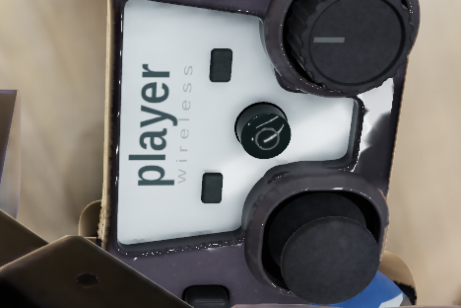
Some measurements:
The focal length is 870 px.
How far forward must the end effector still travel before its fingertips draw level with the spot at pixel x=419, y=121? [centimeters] Approximately 4.1 cm.
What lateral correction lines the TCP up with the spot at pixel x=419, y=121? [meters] Roughly 0.054 m to the right.
